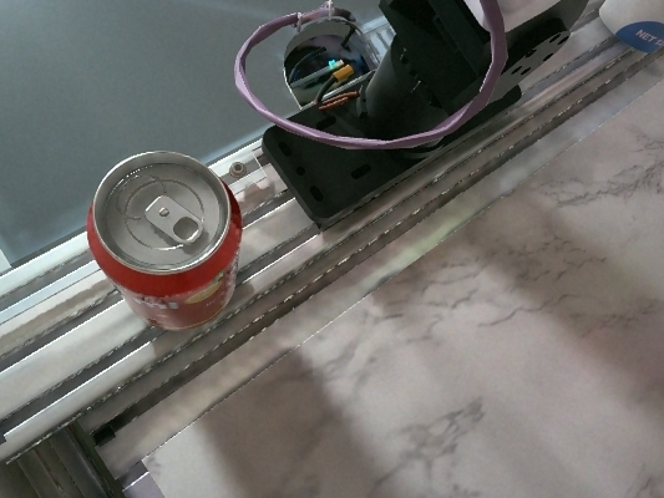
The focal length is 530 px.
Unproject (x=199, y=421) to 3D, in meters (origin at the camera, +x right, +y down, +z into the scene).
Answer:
(-0.075, 0.099, 0.306)

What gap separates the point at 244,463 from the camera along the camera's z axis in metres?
0.304

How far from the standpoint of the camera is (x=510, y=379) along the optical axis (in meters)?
0.352

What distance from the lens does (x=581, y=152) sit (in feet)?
1.390

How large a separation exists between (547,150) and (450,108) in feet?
0.618

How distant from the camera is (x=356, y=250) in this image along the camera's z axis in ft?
1.240

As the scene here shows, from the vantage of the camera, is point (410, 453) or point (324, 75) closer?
point (410, 453)

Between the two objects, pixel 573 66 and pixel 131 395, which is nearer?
pixel 131 395

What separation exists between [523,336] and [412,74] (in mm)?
193

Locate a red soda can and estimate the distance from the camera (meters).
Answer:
(184, 270), 0.218 meters

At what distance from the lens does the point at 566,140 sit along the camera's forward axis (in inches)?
17.65

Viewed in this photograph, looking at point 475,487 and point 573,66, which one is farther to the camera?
point 573,66

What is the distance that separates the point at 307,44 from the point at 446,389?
11.01 inches

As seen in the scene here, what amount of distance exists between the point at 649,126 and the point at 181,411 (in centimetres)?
43.7

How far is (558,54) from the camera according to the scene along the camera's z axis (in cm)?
45.3

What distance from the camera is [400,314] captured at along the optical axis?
0.350m

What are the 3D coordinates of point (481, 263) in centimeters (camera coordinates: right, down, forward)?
(10.7, 1.0, 37.4)

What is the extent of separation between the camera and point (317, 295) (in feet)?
1.187
